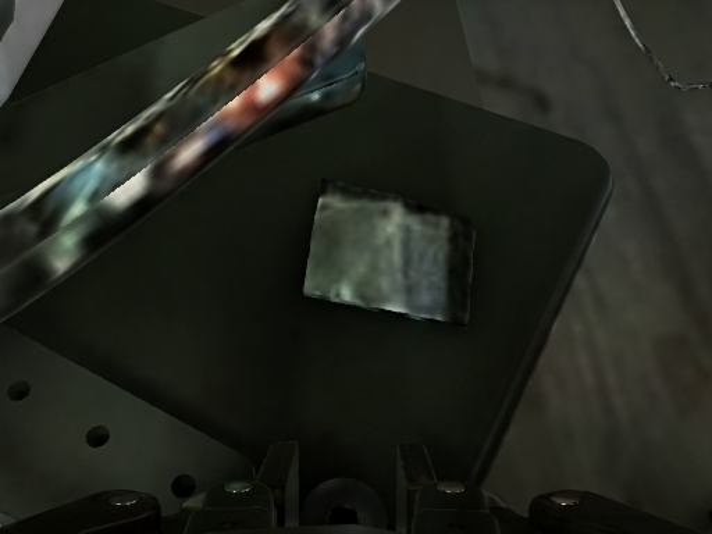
So which is further, the surface at <673, 431> or the small flat rectangle at <401, 244>?
the surface at <673, 431>
I'm trying to tell which is farther from the camera, the surface at <164, 152> or the surface at <466, 280>.
the surface at <466, 280>
farther from camera: the surface at <212, 84> than the surface at <520, 441>?
no
Does the surface at <648, 193> fall at a range of less than 80 centimetres from the camera?
no
